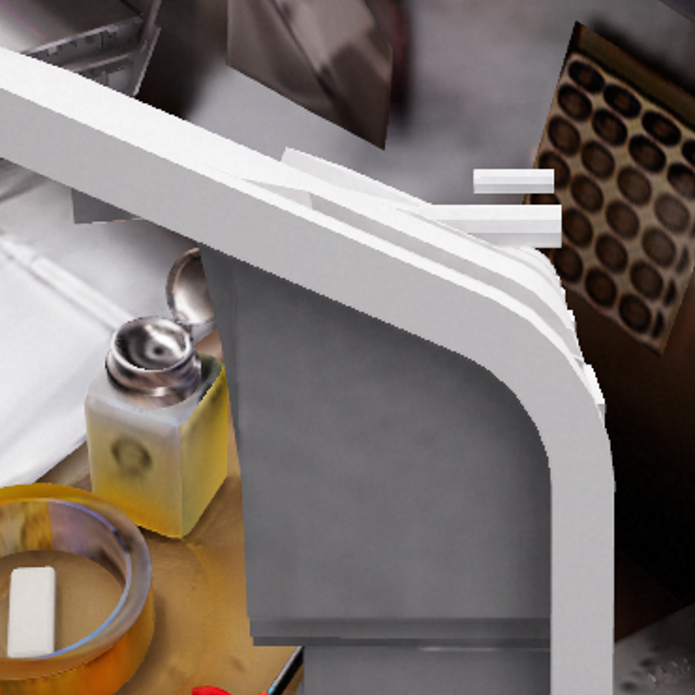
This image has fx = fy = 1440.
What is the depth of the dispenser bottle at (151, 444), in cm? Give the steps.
Real size ≈ 6.6 cm
Edges: (88, 444), (226, 444)
Size in pixels = 226 − 88 = 138 px
Depth = focal length × real size / size in pixels = 1440 × 6.6 / 138 = 68.9 cm
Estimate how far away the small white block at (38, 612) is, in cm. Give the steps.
Real size ≈ 2.0 cm
Edges: (9, 612), (56, 612)
Size in pixels = 56 − 9 = 47 px
Depth = focal length × real size / size in pixels = 1440 × 2.0 / 47 = 61.3 cm
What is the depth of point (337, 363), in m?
0.062
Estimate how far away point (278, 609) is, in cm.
6.4
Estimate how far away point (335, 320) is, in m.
0.062
